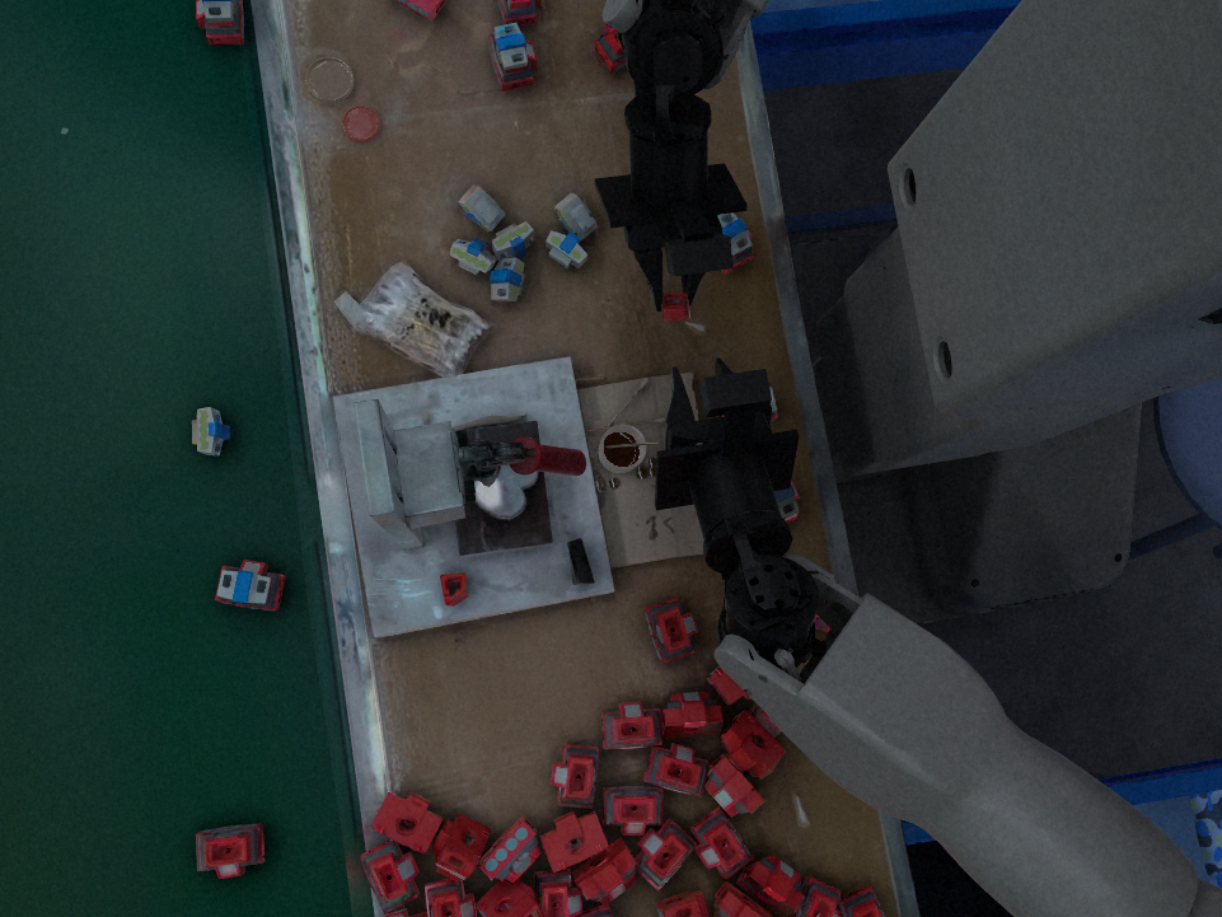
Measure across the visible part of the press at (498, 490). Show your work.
Real size: about 19.8 cm
Edges: (352, 517), (592, 474)
Size in the image = sqrt((592 - 352)^2 + (517 - 474)^2) = 244 px
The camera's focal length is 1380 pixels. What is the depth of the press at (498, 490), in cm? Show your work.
Distance = focal length * real size / size in the image = 1380 * 19.8 / 244 = 112.0 cm
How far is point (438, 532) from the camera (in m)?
1.130
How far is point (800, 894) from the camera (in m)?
1.116
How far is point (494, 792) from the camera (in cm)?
111.8
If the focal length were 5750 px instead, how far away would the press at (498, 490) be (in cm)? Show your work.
Distance = focal length * real size / size in the image = 5750 * 19.8 / 244 = 466.6 cm
